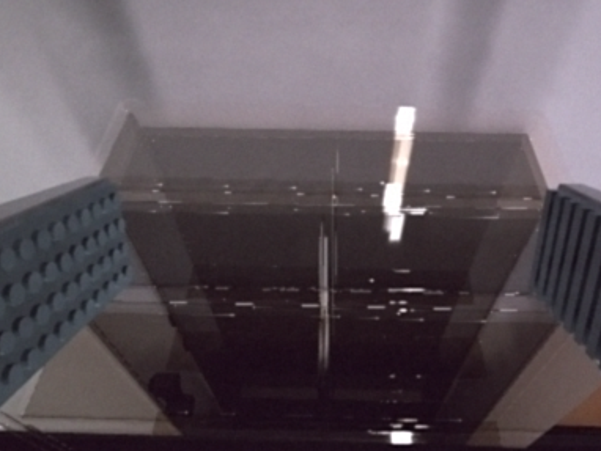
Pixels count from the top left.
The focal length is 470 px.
depth of the spot at pixel (562, 214) (millimeters) = 85
the spot at pixel (57, 46) camera depth (millimeters) = 143
depth order the spot at pixel (542, 286) vs the spot at pixel (151, 27) - farther = spot at pixel (151, 27)
camera depth of the spot at pixel (535, 74) (millimeters) = 136
viewer distance to the spot at pixel (77, 255) (millimeters) = 82
the spot at pixel (84, 206) depth estimate (millimeters) = 86
true distance the spot at pixel (151, 27) to the spot at pixel (562, 214) (millimeters) = 115
